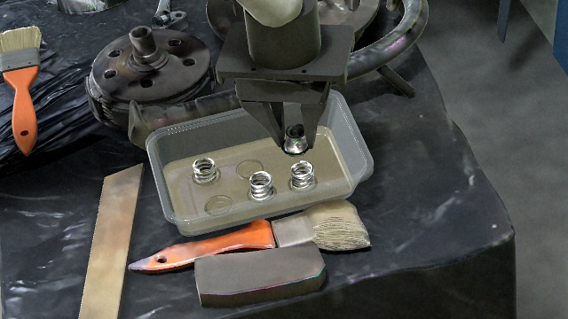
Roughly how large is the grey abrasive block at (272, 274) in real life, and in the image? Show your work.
Physical size ≈ 9.8 cm
Edges: (196, 284), (324, 268)
Apparent size = √((324 - 196)² + (284 - 268)²) = 129 px
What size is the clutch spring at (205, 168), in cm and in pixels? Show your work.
Physical size ≈ 2.0 cm
Edges: (205, 157), (205, 181)
Apparent size = 181 - 157 = 24 px
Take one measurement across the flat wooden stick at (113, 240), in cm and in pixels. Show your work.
Physical size ≈ 3.2 cm
Edges: (93, 237), (131, 244)
Apparent size = √((131 - 93)² + (244 - 237)²) = 39 px
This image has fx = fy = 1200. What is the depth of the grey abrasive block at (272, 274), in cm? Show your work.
Distance from the camera = focal length · physical size / apparent size = 1200 · 9.8 / 129 = 91.2 cm
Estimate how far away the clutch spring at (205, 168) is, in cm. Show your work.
Distance from the camera = focal length · physical size / apparent size = 1200 · 2.0 / 24 = 100.0 cm
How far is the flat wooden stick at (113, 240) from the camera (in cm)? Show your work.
Distance from the camera = focal length · physical size / apparent size = 1200 · 3.2 / 39 = 98.5 cm
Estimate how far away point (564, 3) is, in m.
2.21
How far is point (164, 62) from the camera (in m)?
1.09
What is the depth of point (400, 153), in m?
1.03
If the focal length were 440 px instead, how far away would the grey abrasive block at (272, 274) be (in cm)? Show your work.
Distance from the camera = focal length · physical size / apparent size = 440 · 9.8 / 129 = 33.4 cm
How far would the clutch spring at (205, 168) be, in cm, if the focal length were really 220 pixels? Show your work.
Distance from the camera = focal length · physical size / apparent size = 220 · 2.0 / 24 = 18.3 cm
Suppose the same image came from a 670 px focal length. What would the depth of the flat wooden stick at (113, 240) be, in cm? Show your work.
Distance from the camera = focal length · physical size / apparent size = 670 · 3.2 / 39 = 55.0 cm
